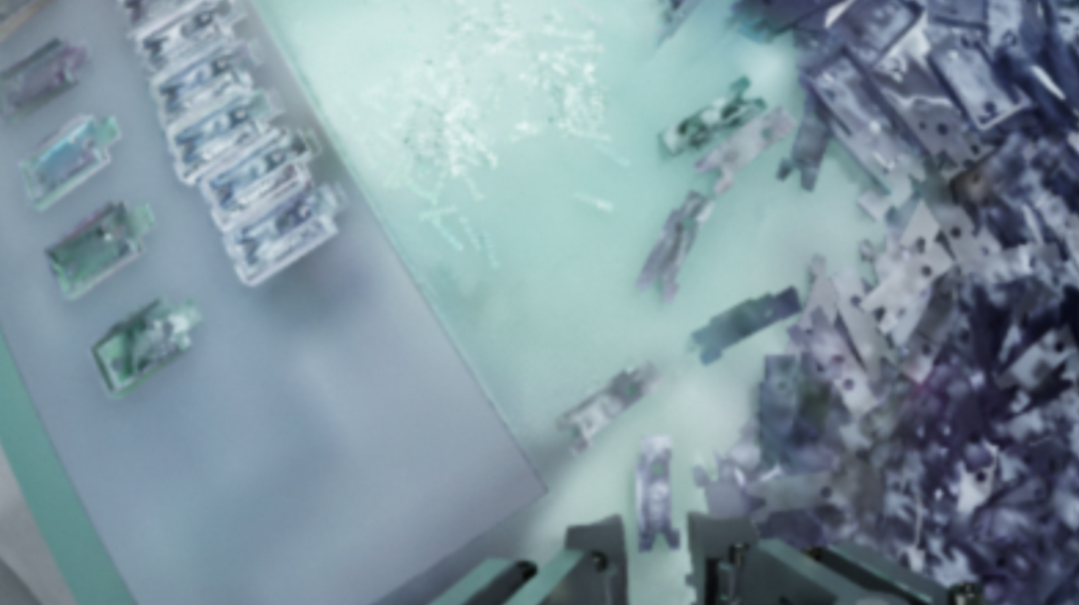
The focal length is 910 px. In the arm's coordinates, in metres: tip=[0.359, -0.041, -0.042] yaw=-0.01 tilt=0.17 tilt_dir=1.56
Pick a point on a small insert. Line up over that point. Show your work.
Small insert: at (648, 510)
Where the gripper would land: (649, 517)
Offset right in the image ≈ 0.000 m
Offset up in the image ≈ 0.002 m
Image right, in the arm's axes = (cos(yaw), sin(yaw)) = (cos(-0.01), sin(-0.01)) = (1.000, -0.010)
Image up, in the arm's axes = (-sin(yaw), cos(yaw)) = (0.010, 1.000)
Move = offset right × image right + offset up × image up = 0.000 × (1.000, -0.010) + 0.002 × (0.010, 1.000) = (0.000, 0.002) m
Target = tip + move = (0.359, -0.041) + (0.000, 0.002) = (0.359, -0.039) m
Distance to move = √(0.000² + 0.002²) = 0.002 m
Lined up already (within 0.02 m)? 0.002 < 0.02, so yes
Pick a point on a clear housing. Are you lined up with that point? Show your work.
Clear housing: at (249, 163)
Where the gripper would land: (649, 517)
Offset right in the image ≈ -0.113 m
Offset up in the image ≈ 0.105 m
Image right, in the arm's axes = (cos(yaw), sin(yaw)) = (cos(-0.01), sin(-0.01)) = (1.000, -0.010)
Image up, in the arm's axes = (-sin(yaw), cos(yaw)) = (0.010, 1.000)
Move = offset right × image right + offset up × image up = -0.113 × (1.000, -0.010) + 0.105 × (0.010, 1.000) = (-0.112, 0.106) m
Target = tip + move = (0.359, -0.041) + (-0.112, 0.106) = (0.247, 0.065) m
Distance to move = √((-0.112)² + 0.106²) = 0.154 m
Lined up (within 0.02 m)? 0.154 ≥ 0.02, so no
